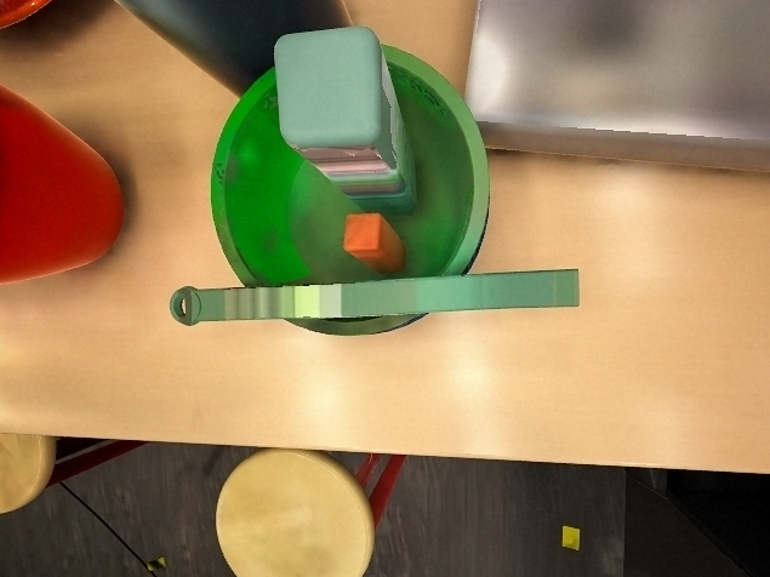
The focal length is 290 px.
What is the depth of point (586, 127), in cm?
15.5
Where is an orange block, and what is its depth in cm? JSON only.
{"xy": [376, 252], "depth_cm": 14.0}
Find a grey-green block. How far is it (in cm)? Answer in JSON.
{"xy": [330, 125], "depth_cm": 9.2}
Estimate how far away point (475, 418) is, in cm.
20.3
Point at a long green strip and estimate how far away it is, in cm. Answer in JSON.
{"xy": [246, 298], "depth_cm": 14.4}
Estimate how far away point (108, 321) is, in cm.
23.4
